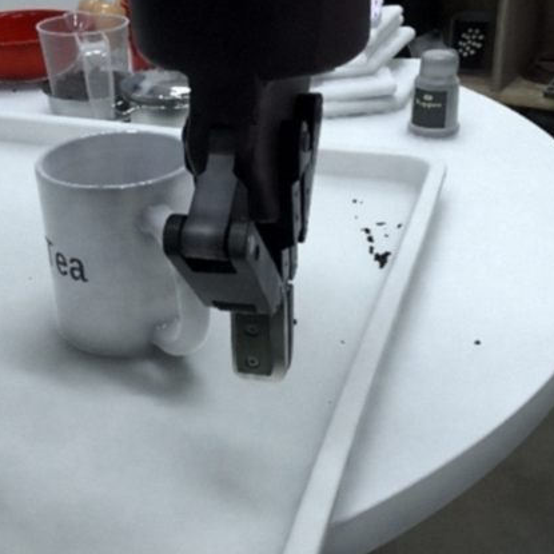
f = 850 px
### Estimate how far from the lens the clear plastic cup located at <67, 43> is. Use centimeters.
Roughly 73 cm.

### From the camera, how far is the spice shaker located at <423, 119> (centimeters)?
Roughly 72 cm.

### Depth estimate for pixel <252, 467>, please. Use centimeters.
Roughly 36 cm.

### does pixel <163, 459> exceed 74 cm in distance from the camera
No.

### Which lies at the greater depth: pixel <262, 341> or pixel <196, 330>?
Pixel <196, 330>.

### So how far away from us is pixel <99, 455> in this picture (centimeters)?
Roughly 37 cm.

